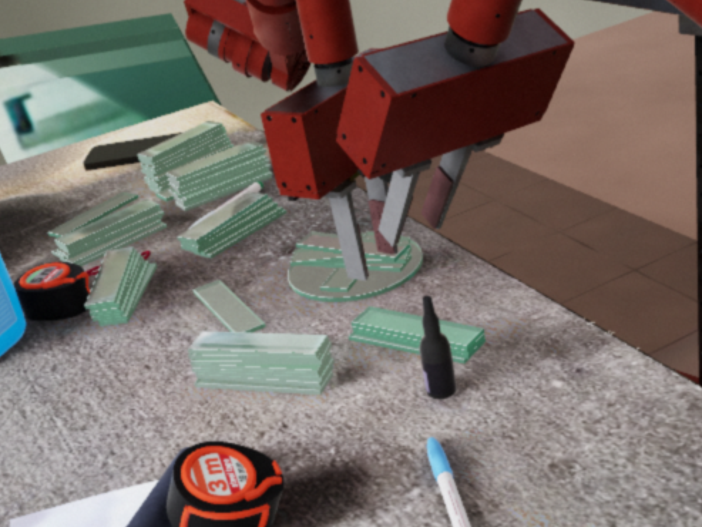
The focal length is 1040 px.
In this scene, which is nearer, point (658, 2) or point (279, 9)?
point (279, 9)

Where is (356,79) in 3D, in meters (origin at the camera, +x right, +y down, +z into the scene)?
(0.004, -0.120, 0.681)

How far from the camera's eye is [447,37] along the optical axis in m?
0.694

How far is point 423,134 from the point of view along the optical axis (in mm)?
707

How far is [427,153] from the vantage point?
0.727m

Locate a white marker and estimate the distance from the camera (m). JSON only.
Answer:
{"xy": [463, 524], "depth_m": 0.689}

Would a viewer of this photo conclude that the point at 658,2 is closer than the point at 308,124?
No

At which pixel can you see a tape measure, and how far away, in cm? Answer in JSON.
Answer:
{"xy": [228, 510], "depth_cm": 69.8}

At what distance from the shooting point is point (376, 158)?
27.38 inches

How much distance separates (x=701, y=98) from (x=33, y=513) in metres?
0.885

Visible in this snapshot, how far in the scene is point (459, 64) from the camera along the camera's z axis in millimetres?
690

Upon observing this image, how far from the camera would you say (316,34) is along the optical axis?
0.858 meters

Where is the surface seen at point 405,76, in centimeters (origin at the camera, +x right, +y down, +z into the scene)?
(3.5, -12.0, 67.2)

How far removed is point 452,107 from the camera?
0.702m

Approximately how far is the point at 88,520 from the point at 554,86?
0.470 meters

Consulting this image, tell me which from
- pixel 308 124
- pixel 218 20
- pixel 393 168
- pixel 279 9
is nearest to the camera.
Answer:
pixel 393 168

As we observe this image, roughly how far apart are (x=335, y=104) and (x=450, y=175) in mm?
123

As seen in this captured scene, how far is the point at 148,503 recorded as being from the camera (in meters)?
0.737

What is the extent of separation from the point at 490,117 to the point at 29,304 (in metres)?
0.570
